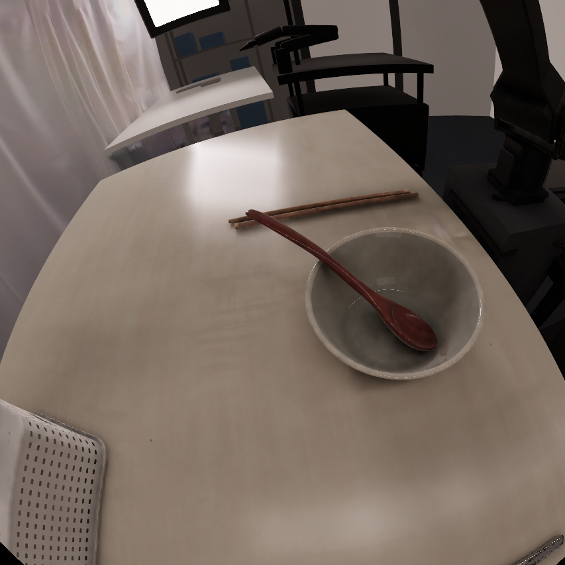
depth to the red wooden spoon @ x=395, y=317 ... 8 in
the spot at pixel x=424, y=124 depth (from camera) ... 50 in
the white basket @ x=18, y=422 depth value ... 5 in
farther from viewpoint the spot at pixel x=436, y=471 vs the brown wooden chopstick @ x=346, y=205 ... the brown wooden chopstick @ x=346, y=205
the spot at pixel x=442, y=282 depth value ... 8 in
